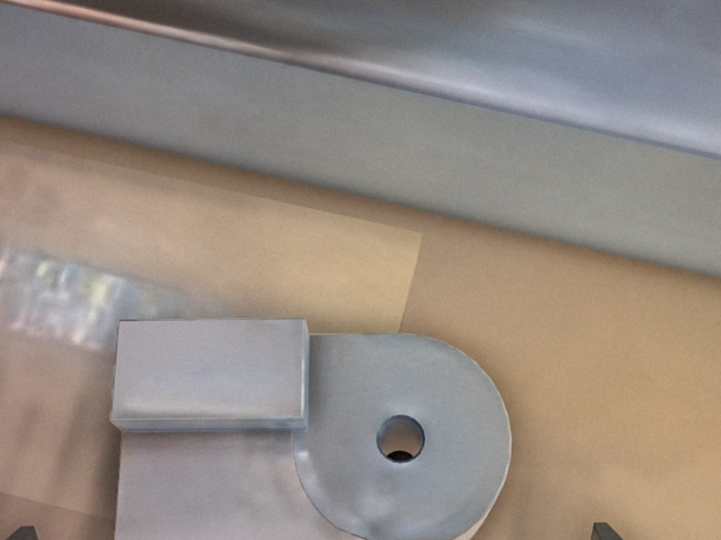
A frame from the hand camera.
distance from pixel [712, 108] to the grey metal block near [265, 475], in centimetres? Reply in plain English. Somewhere around 6.7 cm.
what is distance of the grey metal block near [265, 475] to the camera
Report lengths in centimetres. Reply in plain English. Depth: 12.7 cm.
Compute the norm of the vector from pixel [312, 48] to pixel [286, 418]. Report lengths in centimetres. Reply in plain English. roughly 4.4 cm
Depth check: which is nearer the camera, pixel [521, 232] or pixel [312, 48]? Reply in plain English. It's pixel [312, 48].
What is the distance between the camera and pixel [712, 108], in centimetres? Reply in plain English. That's 12.6 cm.
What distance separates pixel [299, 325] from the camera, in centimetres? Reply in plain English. The camera is 12.7 cm from pixel [299, 325].
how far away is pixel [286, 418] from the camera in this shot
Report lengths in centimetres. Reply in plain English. The camera is 12.3 cm from pixel [286, 418].
